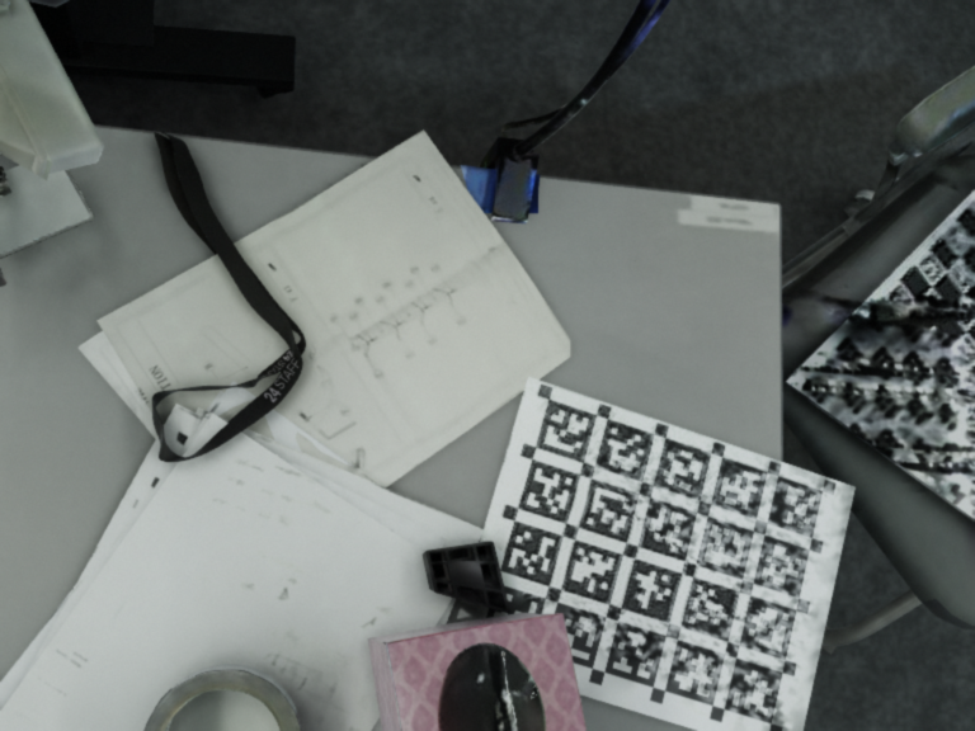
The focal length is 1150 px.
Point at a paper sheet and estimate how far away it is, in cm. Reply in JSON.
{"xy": [155, 475], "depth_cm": 80.4}
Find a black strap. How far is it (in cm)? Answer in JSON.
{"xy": [191, 202], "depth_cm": 84.3}
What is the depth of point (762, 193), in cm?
178.7
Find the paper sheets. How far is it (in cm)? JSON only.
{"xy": [418, 255], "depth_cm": 87.7}
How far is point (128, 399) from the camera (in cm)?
81.6
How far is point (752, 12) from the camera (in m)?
1.85
